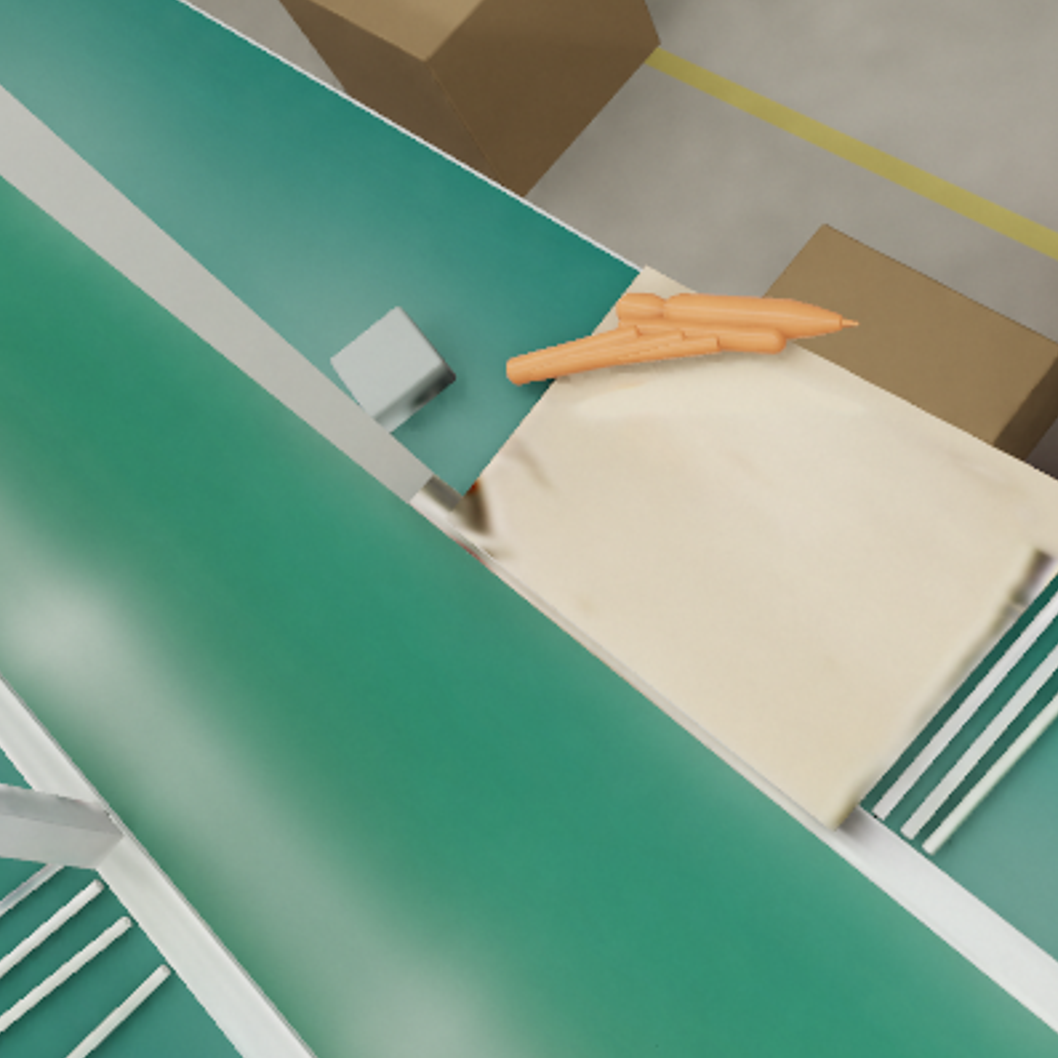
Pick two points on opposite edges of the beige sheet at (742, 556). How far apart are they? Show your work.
Physical span ≈ 34.3 cm
Opposite edges: (644, 679), (879, 388)
Span in the image = √((879 − 644)² + (679 − 388)²) = 374 px
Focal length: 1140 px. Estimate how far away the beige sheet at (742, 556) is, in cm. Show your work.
Depth = focal length × physical span / span in the image = 1140 × 34.3 / 374 = 104.6 cm
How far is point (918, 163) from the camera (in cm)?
209.4
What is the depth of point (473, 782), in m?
1.016
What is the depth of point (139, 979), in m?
1.024
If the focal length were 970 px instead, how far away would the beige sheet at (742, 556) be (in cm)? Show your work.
Depth = focal length × physical span / span in the image = 970 × 34.3 / 374 = 89.0 cm
